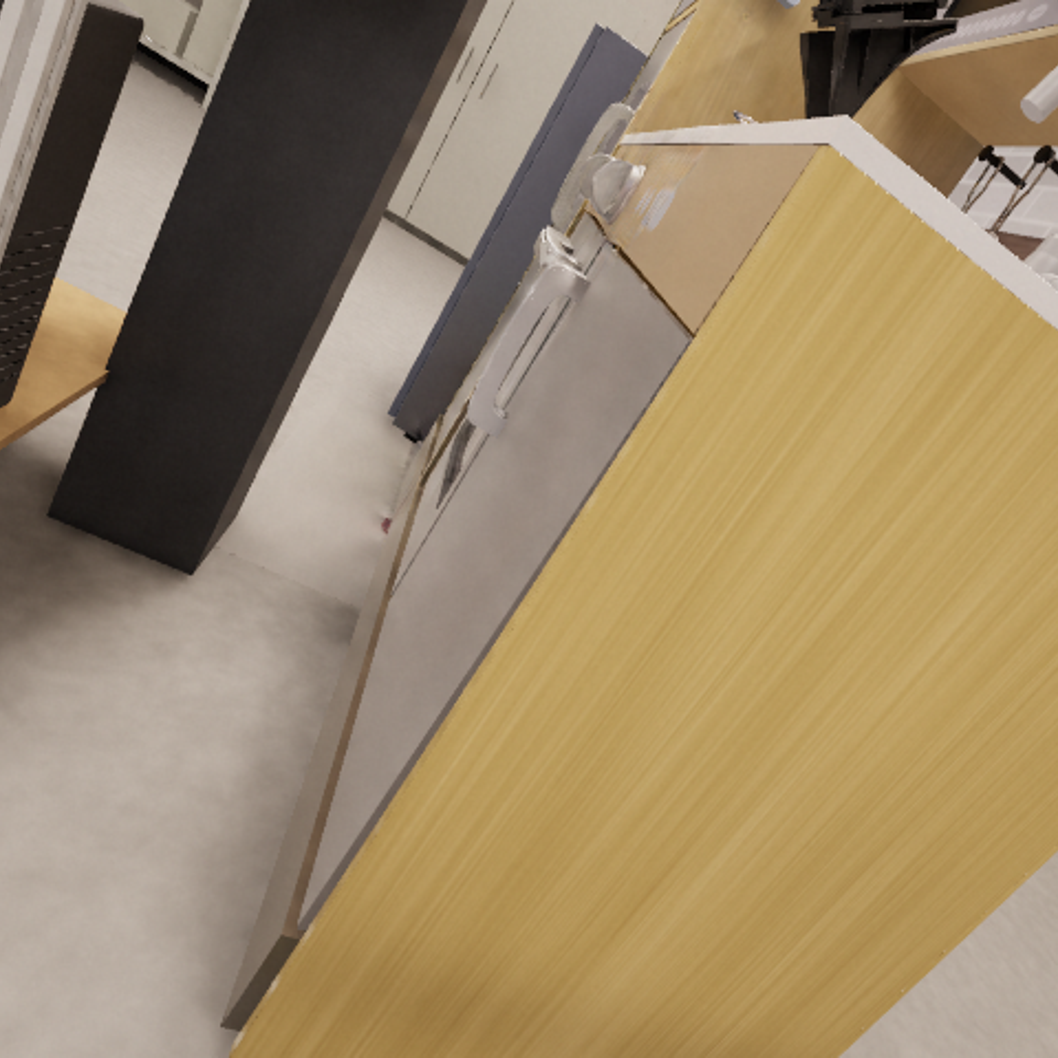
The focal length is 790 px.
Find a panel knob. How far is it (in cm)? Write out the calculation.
Position in the image: (609, 186)
Opposite edges: (595, 208), (627, 161)
Size in pixels = sqrt((627 - 595)^2 + (208 - 161)^2) = 57 px
Actual size ≈ 4.9 cm
Distance from the camera = focal length * actual size / size in pixels = 790 * 4.9 / 57 = 67.9 cm
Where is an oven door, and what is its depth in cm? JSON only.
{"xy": [468, 441], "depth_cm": 100.7}
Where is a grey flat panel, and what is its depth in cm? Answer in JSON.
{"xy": [609, 320], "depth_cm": 50.2}
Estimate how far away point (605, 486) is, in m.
0.350
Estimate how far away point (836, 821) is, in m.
0.461
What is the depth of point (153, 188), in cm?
183.2
